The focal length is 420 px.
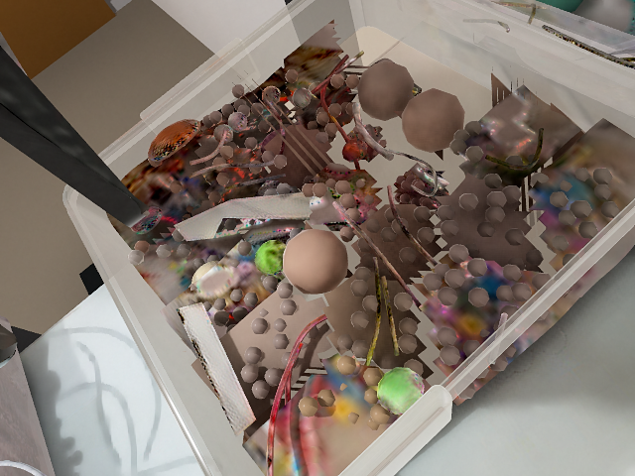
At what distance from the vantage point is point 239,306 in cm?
15.5

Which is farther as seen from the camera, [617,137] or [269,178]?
[269,178]

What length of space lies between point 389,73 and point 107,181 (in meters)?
0.13

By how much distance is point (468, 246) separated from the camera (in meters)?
0.13

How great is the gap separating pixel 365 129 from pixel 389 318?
7.9 cm

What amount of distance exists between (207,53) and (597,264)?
6.320ft

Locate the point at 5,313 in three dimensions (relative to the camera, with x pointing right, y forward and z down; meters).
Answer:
(-1.074, 1.446, 0.261)

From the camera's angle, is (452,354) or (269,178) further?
(269,178)

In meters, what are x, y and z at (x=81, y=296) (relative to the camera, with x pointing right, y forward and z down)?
(-0.779, 1.389, 0.192)

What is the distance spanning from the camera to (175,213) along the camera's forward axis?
0.19m

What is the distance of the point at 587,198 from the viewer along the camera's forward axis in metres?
0.13

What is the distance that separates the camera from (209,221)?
16.2 centimetres

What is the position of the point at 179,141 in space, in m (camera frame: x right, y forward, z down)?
(-0.056, 0.171, -0.039)

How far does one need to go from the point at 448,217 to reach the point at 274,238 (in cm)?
6.7

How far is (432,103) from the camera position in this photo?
154 millimetres

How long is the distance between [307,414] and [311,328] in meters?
0.03

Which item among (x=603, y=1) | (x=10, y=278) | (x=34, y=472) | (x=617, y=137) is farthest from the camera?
(x=10, y=278)

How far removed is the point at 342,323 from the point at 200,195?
9.1cm

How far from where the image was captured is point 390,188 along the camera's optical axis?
0.465 ft

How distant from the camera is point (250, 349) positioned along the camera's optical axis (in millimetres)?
138

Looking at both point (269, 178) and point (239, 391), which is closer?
point (239, 391)

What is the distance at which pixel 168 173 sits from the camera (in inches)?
7.25

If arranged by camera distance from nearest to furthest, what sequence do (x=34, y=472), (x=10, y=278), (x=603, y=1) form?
(x=34, y=472) < (x=603, y=1) < (x=10, y=278)
